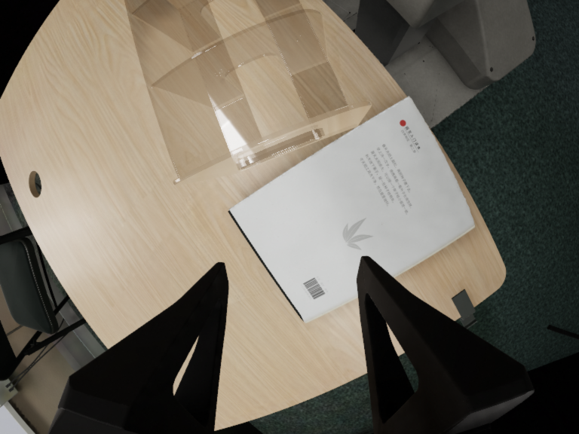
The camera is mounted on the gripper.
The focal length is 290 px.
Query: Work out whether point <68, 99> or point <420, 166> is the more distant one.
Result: point <68, 99>
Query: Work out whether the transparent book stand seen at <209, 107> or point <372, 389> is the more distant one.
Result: transparent book stand seen at <209, 107>
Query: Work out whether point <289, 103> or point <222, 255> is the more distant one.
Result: point <222, 255>
